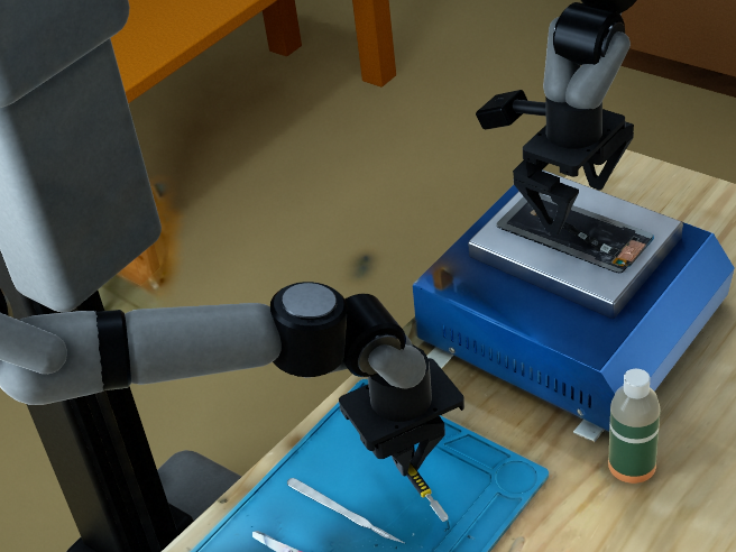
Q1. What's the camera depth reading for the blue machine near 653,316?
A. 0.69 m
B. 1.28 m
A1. B.

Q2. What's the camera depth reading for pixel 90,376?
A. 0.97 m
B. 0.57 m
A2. A.

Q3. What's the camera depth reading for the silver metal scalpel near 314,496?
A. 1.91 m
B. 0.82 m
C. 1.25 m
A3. C.

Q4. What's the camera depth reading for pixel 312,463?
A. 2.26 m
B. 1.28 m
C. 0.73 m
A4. B.

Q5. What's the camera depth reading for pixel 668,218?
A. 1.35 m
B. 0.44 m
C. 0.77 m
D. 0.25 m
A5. A.

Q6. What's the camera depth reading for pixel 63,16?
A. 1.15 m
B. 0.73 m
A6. A.

